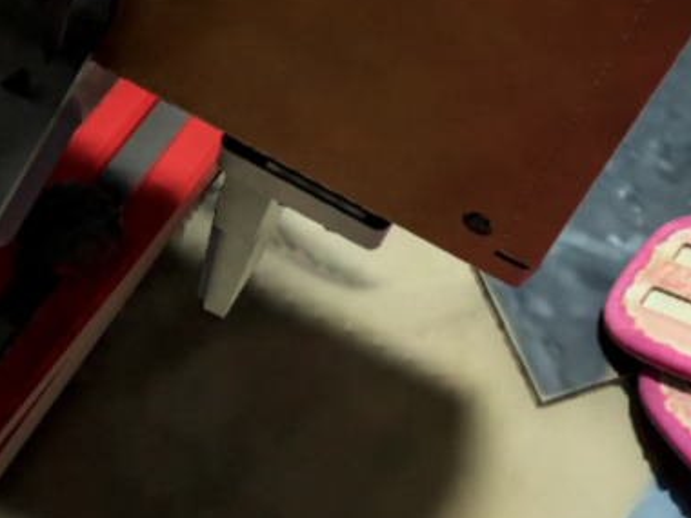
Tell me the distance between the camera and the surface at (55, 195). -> Roughly 26.6 cm.
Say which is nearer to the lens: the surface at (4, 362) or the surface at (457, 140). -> The surface at (457, 140).
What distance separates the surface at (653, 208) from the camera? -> Roughly 30.7 cm.
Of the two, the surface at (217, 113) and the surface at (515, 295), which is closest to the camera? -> The surface at (217, 113).
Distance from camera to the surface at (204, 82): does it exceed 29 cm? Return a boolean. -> False
